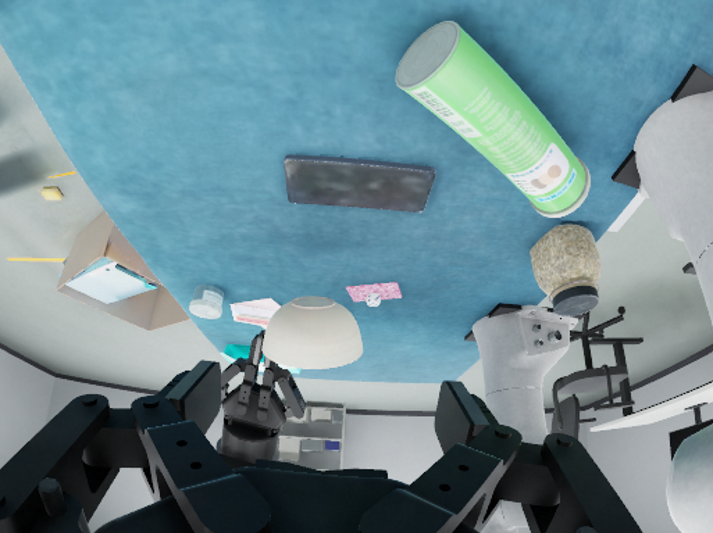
What's the physical length of the black smartphone? A rough figure will do.
16 cm
The jar at <551, 254> is how far from the camera? A rough figure will do.
44 cm
From the camera, how far is the green chips can at <507, 115>? A rough figure will do.
24 cm
